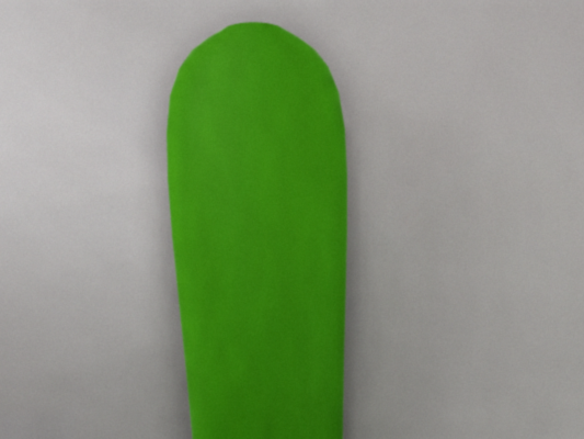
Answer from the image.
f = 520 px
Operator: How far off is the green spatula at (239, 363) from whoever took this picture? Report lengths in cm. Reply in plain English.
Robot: From the viewpoint of this photo, the green spatula at (239, 363) is 7.3 centimeters away.
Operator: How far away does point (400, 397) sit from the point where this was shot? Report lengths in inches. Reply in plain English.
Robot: Point (400, 397) sits 3.7 inches from the camera.
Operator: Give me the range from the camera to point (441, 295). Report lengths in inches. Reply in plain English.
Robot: From where the picture was taken, point (441, 295) is about 3.7 inches away.
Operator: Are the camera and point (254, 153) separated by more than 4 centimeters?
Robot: yes
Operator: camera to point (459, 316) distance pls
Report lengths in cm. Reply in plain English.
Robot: The range from the camera to point (459, 316) is 9.5 centimeters.
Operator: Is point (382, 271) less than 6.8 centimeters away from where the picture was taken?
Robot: no
